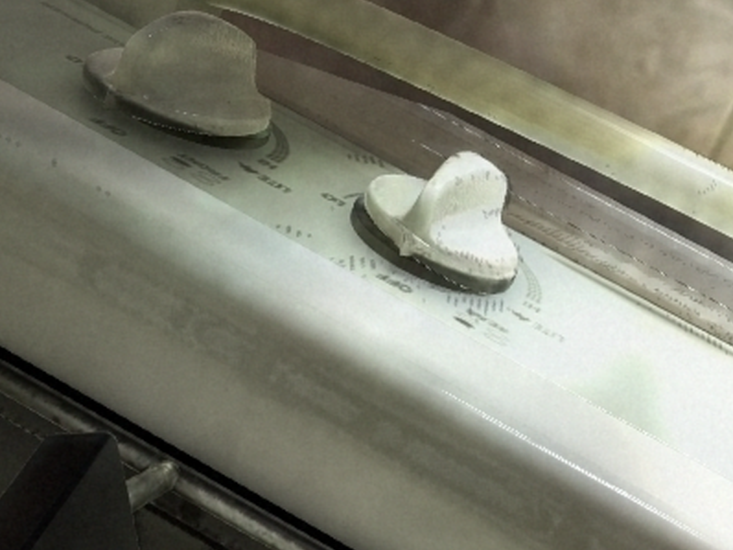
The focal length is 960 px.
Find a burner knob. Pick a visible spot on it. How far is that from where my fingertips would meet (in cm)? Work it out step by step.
Where the fingertips would meet: at (490, 451), depth: about 12.4 cm
Burner knob: at (172, 59), depth: about 26.8 cm
Forward = object depth - fingertip depth = 26.8 - 12.4 = 14.4 cm
Right of the fingertips: about -8.6 cm
Down from the fingertips: about -9.7 cm
Straight-line distance = sqrt(forward^2 + right^2 + down^2) = sqrt(14.4^2 + (-8.6)^2 + (-9.7)^2) = 19.4 cm
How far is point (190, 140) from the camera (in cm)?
27.4
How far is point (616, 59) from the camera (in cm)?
106.4
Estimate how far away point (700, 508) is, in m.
0.22
